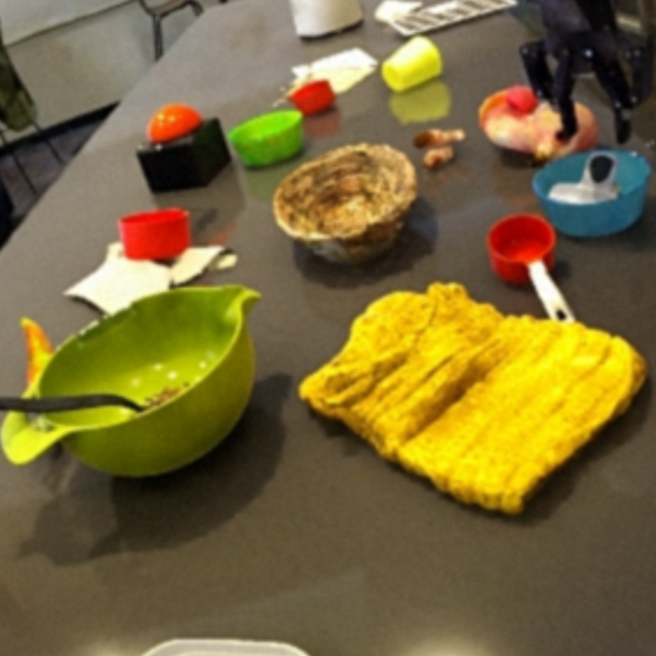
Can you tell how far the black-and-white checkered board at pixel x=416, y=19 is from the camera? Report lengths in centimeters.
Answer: 161.2
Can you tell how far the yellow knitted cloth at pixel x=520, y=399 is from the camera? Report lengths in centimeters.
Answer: 52.1
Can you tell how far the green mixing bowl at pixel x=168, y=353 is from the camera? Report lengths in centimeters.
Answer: 69.8
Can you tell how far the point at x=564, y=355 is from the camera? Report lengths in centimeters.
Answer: 53.7
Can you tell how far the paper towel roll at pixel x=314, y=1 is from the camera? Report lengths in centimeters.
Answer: 171.2
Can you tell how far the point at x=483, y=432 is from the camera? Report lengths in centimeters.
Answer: 51.1
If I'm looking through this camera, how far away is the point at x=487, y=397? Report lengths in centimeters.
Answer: 53.7
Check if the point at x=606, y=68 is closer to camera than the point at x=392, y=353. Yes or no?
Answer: no
